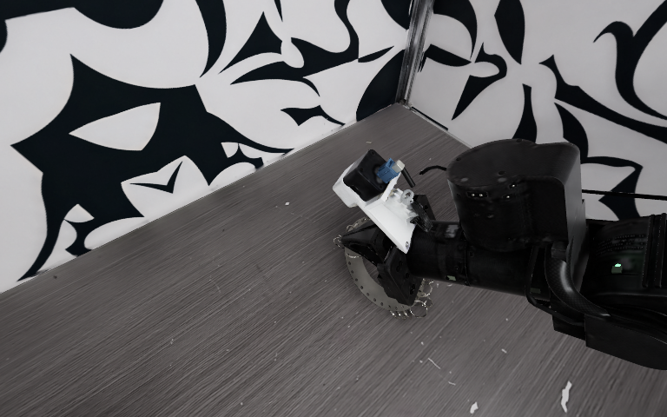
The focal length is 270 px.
camera range to the keyring at column 368, row 287: 34.9cm
range pixel column 572, row 288 to the keyring at column 368, row 287: 21.7cm
range to pixel column 208, row 248: 43.9cm
pixel column 362, row 303 vs pixel column 342, row 223 closest: pixel column 362, row 303
